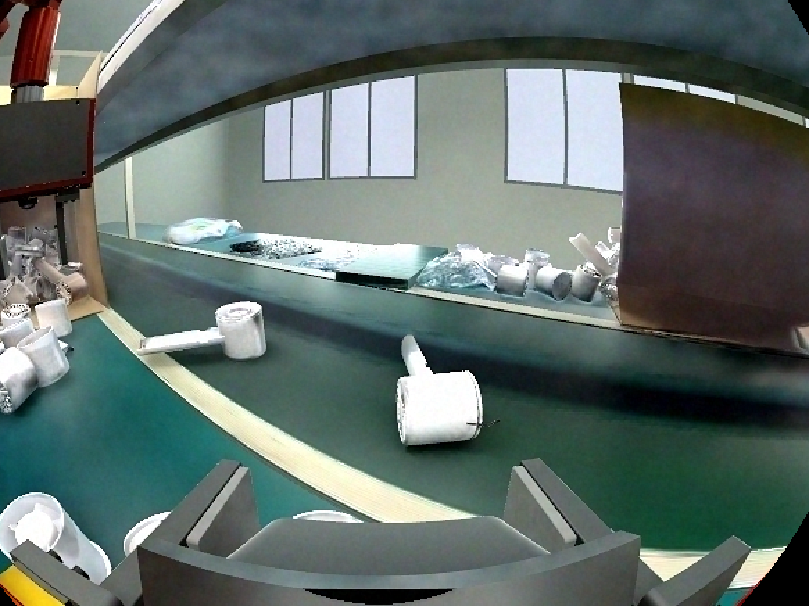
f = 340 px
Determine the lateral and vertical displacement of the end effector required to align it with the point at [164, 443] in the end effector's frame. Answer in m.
left 0.180, down 0.069

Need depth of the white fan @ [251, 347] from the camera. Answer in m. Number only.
0.370

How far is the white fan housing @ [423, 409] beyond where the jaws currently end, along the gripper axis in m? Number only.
0.144

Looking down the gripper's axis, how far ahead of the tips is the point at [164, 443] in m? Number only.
0.136

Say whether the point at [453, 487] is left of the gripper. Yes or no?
No

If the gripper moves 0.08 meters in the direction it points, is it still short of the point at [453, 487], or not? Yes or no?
Yes

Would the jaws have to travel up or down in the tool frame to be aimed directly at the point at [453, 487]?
down

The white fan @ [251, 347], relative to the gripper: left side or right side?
left

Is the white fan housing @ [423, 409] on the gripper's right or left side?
right

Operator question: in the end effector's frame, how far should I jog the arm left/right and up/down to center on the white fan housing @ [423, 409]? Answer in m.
right 0.031, down 0.024

